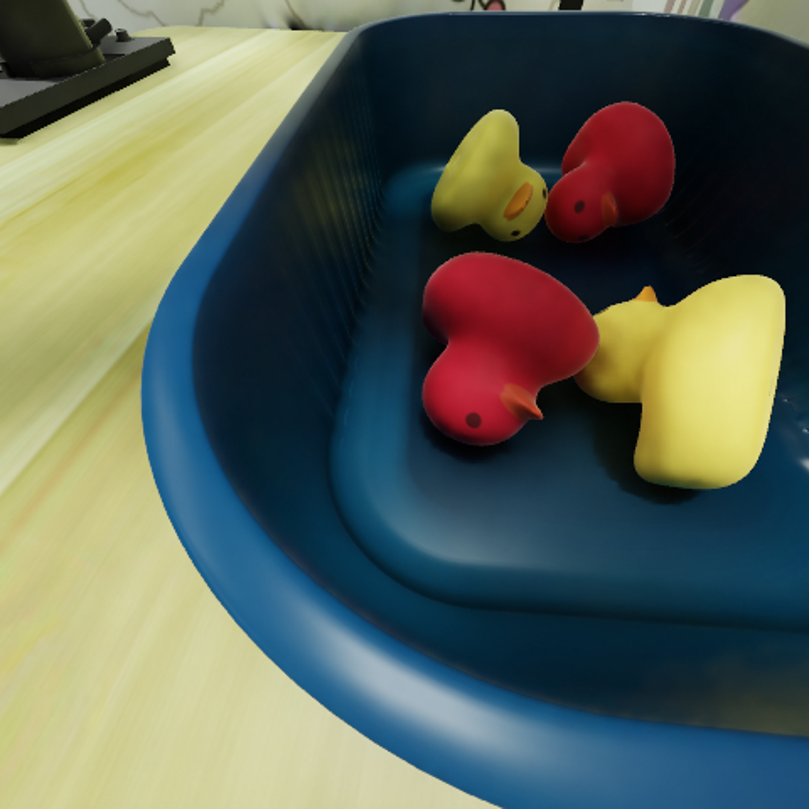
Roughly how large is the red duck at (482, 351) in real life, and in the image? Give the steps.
Actual size ≈ 4.1 cm
Endpoints: (428, 417), (547, 274)
Size in pixels = √((547 - 428)² + (417 - 274)²) = 186 px
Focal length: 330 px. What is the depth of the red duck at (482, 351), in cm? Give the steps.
Depth = focal length × actual size / size in pixels = 330 × 4.1 / 186 = 7.3 cm
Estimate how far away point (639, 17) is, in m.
0.144
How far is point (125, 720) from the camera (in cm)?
6.6
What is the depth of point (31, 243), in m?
0.159
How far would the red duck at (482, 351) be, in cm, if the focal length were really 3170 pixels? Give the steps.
Depth = focal length × actual size / size in pixels = 3170 × 4.1 / 186 = 69.9 cm
